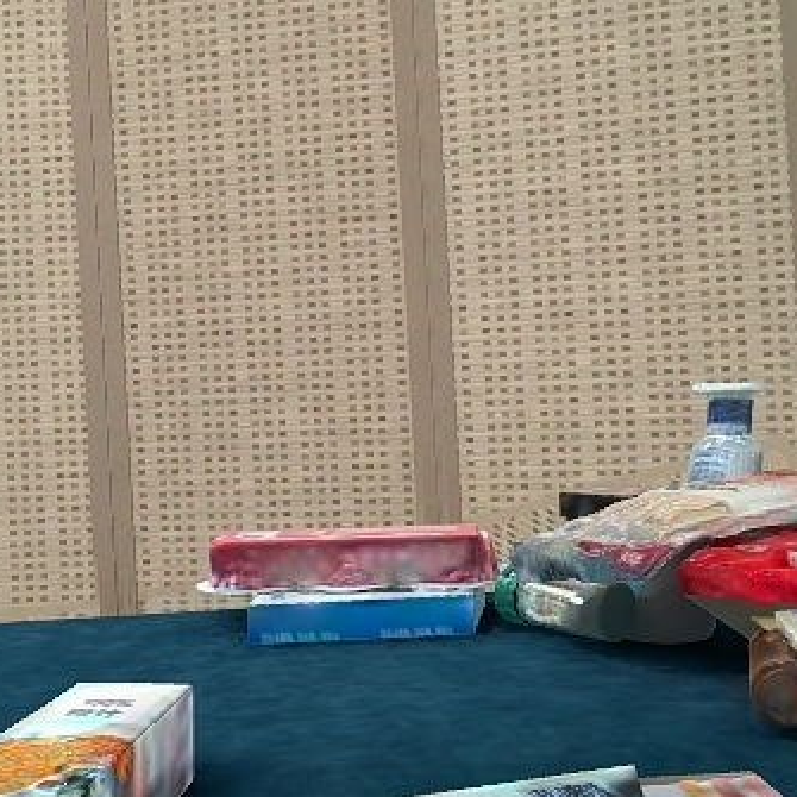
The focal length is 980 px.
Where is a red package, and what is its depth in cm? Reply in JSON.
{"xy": [465, 550], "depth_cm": 67.1}
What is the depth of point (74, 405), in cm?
149.0
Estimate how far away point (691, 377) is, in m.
1.32
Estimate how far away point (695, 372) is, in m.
1.32
